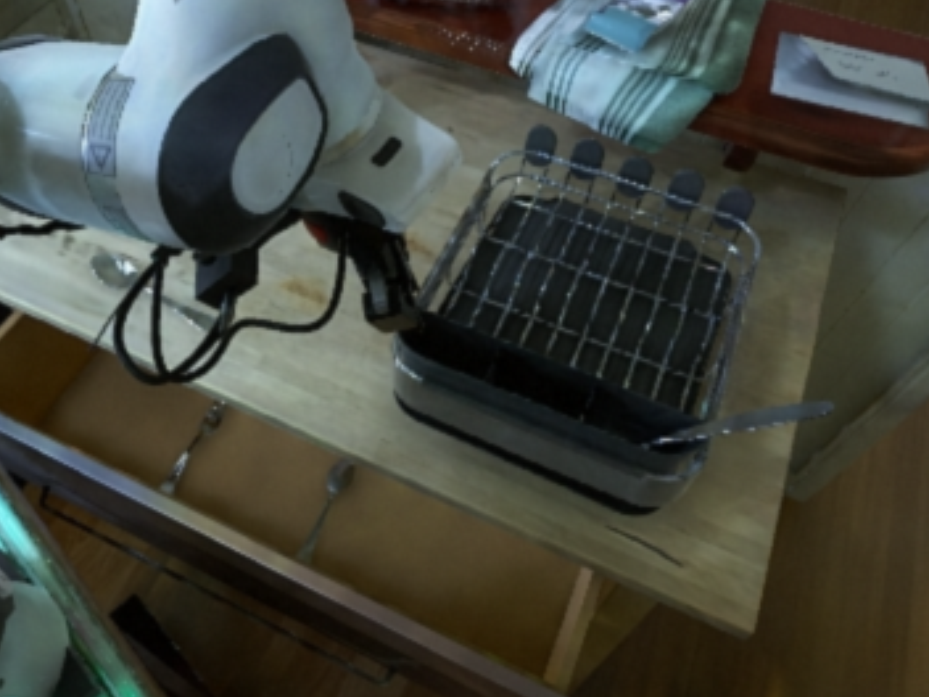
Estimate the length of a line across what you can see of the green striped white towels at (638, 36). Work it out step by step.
Actual span ≈ 26.4 cm
Edge pixels: (551, 7), (743, 71)
Span in the image = √((743 − 551)² + (71 − 7)²) = 202 px
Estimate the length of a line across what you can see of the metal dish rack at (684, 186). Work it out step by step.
Actual span ≈ 33.7 cm
Edge pixels: (469, 202), (743, 311)
Span in the image = √((743 − 469)² + (311 − 202)²) = 295 px
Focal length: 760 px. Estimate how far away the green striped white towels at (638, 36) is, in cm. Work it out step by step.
Depth = focal length × actual span / span in the image = 760 × 26.4 / 202 = 99.3 cm
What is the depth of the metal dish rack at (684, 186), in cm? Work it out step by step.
Depth = focal length × actual span / span in the image = 760 × 33.7 / 295 = 86.8 cm
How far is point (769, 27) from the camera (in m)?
1.013
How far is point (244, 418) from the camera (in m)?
1.105
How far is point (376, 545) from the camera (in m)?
1.000
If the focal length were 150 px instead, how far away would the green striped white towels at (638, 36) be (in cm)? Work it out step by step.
Depth = focal length × actual span / span in the image = 150 × 26.4 / 202 = 19.6 cm
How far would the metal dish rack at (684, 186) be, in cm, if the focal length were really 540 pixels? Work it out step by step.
Depth = focal length × actual span / span in the image = 540 × 33.7 / 295 = 61.7 cm
